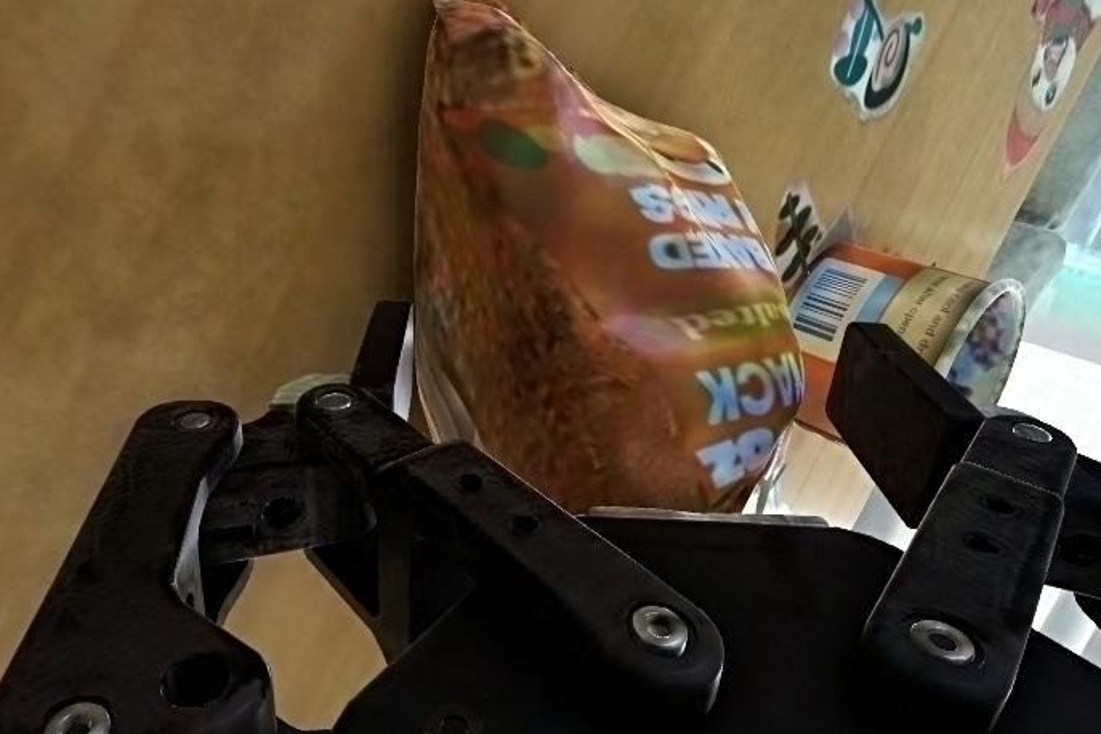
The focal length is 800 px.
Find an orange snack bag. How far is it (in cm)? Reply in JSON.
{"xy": [553, 284], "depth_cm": 13.8}
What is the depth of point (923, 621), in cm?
7.5
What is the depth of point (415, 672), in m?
0.075
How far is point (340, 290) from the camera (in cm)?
17.3
